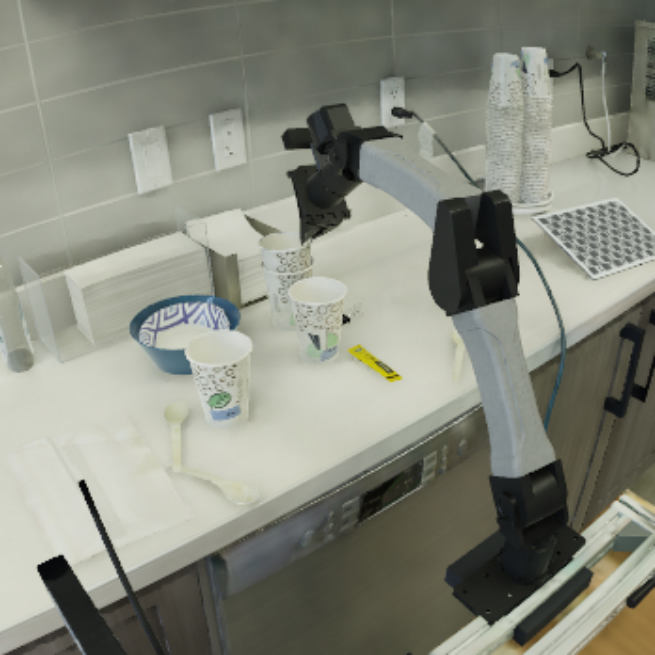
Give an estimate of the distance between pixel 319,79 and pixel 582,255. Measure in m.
0.64 metres

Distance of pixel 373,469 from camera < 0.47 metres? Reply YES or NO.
NO

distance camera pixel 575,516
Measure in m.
1.66 metres

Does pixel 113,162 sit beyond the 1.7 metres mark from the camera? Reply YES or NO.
NO

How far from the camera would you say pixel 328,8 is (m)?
1.32 metres

